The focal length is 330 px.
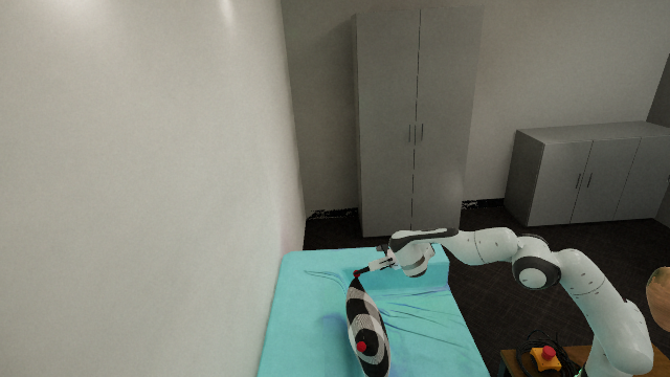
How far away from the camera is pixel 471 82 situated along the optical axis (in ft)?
8.177

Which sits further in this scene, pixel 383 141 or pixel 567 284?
pixel 383 141

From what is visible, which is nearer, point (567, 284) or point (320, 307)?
point (567, 284)

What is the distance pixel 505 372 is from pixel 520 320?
3.224 feet

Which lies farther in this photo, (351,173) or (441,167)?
(351,173)

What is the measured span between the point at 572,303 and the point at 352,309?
188.7cm

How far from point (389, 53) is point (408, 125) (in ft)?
1.838

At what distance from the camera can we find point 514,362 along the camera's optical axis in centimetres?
129.1

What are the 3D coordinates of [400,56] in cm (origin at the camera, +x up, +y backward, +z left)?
(96.8, -239.9, -47.8)

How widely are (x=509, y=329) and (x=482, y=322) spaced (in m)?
0.161

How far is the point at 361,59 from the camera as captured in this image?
2.400 m

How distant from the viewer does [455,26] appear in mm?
2326

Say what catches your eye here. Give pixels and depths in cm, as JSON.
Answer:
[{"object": "coiled black cable", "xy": [529, 346], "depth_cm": 133.8}, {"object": "yellow emergency stop box", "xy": [548, 357], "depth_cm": 122.0}]

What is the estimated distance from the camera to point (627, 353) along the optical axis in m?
0.891

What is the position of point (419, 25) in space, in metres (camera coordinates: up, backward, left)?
(1.150, -2.316, -0.595)

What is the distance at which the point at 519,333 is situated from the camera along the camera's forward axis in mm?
2071

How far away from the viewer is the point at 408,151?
271.5cm

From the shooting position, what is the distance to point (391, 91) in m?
2.505
